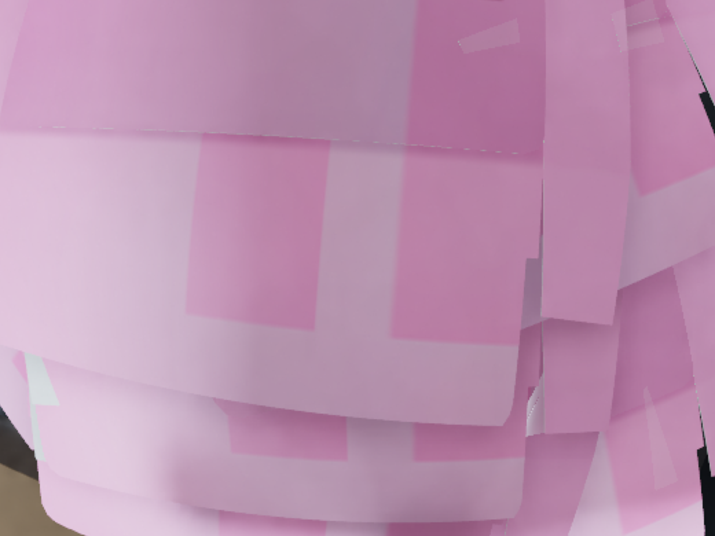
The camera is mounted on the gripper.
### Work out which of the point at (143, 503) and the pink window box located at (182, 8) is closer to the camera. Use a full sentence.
In the comparison between the point at (143, 503) and the pink window box located at (182, 8), the closer to the camera is the pink window box located at (182, 8).

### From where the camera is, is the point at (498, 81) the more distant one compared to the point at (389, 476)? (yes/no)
no

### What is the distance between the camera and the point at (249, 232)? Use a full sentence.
The point at (249, 232) appears at a camera distance of 12.4 centimeters.

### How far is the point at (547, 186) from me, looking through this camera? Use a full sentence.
The point at (547, 186) appears at a camera distance of 11.6 centimeters.

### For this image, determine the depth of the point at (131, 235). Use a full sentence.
In camera coordinates, the point at (131, 235) has a depth of 12.7 centimeters.

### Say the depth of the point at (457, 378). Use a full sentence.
Relative to the camera, the point at (457, 378) sits at a depth of 12.0 centimeters.

